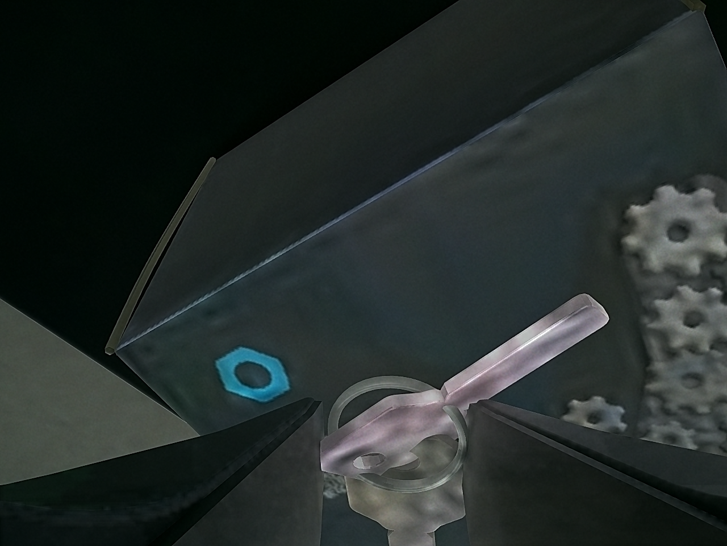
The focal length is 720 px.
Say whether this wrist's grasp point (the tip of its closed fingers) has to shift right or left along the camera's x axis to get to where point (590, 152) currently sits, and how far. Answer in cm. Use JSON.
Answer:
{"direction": "right", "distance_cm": 3.0}

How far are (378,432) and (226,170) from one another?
10.8cm

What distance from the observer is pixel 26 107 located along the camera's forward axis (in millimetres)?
196

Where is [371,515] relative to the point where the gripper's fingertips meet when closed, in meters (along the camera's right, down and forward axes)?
(-0.002, 0.015, 0.006)

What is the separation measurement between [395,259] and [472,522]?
0.139ft

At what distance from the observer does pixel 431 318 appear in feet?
0.398

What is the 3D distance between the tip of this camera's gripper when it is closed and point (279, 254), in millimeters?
33

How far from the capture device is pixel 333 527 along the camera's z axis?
0.149 m

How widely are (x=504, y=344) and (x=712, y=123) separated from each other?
1.83 inches

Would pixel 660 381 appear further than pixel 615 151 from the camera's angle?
Yes

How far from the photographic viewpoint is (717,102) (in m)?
0.101

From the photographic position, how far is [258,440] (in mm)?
57

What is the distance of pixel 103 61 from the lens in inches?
7.42

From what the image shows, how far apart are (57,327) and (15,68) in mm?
84

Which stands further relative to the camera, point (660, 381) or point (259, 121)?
point (259, 121)

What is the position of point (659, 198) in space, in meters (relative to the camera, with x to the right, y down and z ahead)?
(0.045, -0.011, 0.109)

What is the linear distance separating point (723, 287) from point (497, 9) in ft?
0.238

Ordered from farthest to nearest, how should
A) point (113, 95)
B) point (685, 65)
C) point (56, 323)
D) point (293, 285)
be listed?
point (56, 323)
point (113, 95)
point (293, 285)
point (685, 65)

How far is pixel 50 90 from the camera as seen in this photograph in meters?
0.193

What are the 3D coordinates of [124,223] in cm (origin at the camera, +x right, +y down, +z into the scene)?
(-7.1, -1.5, 21.3)

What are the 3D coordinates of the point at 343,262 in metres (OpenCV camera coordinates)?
(-0.003, -0.002, 0.116)

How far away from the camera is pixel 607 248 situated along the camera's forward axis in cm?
11.4

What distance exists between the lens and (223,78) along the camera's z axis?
0.190 m

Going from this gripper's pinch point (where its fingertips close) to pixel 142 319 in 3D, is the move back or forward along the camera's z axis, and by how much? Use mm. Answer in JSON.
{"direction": "forward", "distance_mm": 29}

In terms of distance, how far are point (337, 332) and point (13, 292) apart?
0.486ft

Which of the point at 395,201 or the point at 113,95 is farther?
the point at 113,95

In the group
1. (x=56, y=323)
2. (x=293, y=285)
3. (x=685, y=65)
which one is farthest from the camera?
(x=56, y=323)
